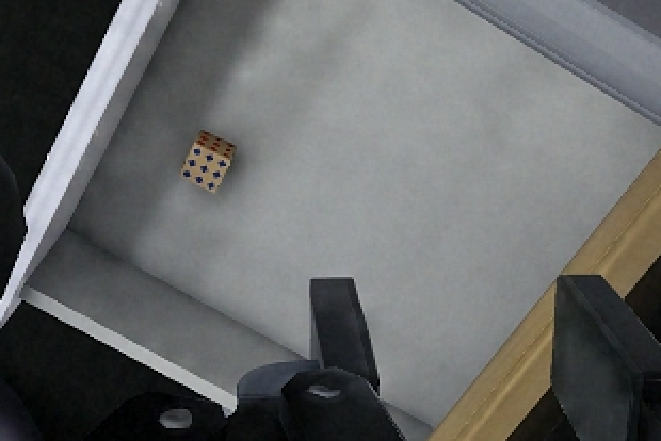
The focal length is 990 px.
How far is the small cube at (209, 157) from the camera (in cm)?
71.8
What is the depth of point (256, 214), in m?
0.733
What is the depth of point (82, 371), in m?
1.670
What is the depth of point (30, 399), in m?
1.709
